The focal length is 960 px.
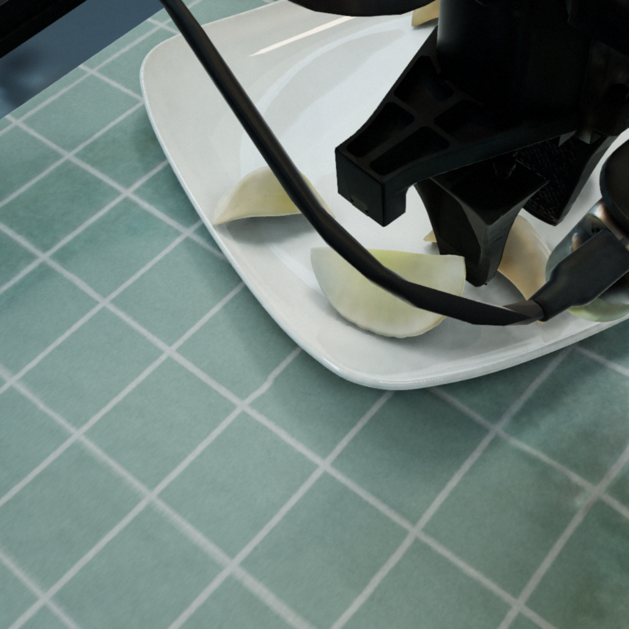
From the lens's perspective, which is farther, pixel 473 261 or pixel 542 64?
pixel 473 261

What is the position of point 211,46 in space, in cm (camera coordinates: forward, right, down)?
(20.8, -2.2, -5.8)

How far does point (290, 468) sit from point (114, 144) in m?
0.19

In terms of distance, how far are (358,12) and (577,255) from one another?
89 millimetres

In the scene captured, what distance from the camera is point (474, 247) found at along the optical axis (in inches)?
13.16

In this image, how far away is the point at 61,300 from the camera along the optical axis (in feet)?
1.27

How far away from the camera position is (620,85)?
26.4cm

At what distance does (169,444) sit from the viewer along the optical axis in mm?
343

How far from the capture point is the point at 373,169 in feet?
0.88

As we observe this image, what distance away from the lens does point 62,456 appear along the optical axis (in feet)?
1.13

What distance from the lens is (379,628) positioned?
0.969 ft

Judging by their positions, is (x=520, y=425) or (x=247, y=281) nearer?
(x=520, y=425)

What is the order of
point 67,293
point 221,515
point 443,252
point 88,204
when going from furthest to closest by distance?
point 88,204 > point 67,293 > point 443,252 > point 221,515

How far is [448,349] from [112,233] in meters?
0.16

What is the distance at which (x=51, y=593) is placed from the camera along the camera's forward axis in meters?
0.31

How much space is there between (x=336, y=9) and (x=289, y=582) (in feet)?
0.58

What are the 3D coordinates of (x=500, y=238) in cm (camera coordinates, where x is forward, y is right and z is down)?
(32.6, 6.3, -2.6)

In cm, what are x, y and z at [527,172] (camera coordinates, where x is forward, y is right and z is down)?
(29.0, 6.4, -4.3)

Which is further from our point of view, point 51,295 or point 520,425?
point 51,295

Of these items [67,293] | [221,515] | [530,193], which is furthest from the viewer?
[67,293]

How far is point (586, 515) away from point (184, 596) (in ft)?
0.43

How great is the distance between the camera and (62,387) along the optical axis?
362mm
